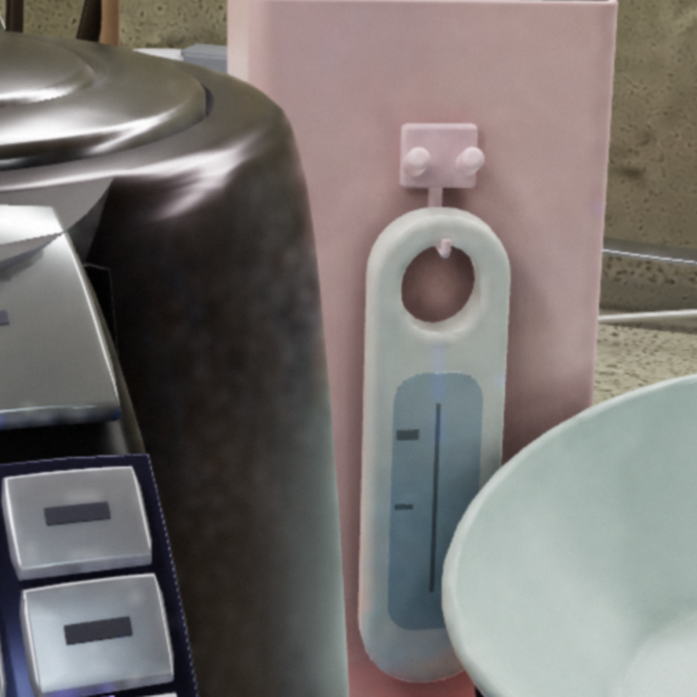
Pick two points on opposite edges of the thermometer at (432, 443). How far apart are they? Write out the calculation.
Real span ≈ 3.7 cm
Endpoints: (363, 442), (502, 446)
Apparent span = √((502 − 363)² + (446 − 442)²) = 139 px
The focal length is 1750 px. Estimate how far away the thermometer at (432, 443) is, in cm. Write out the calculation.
Depth = focal length × real span ÷ apparent span = 1750 × 3.7 ÷ 139 = 46.6 cm
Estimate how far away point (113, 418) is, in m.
0.179
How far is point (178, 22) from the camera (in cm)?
92.3
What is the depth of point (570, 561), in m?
0.468
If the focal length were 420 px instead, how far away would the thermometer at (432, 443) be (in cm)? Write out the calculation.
Depth = focal length × real span ÷ apparent span = 420 × 3.7 ÷ 139 = 11.2 cm
